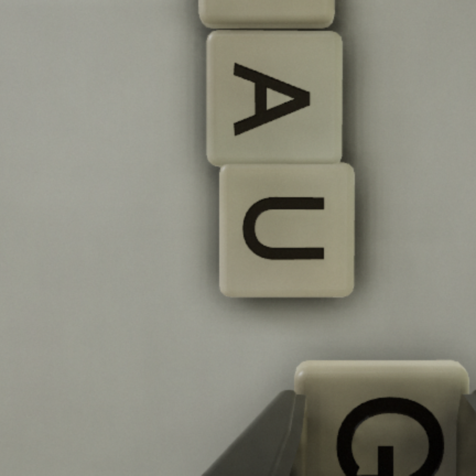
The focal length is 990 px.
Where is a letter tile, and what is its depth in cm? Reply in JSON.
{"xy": [289, 74], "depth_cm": 13.6}
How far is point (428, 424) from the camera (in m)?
0.10
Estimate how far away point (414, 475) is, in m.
0.11
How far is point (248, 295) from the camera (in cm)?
13.7
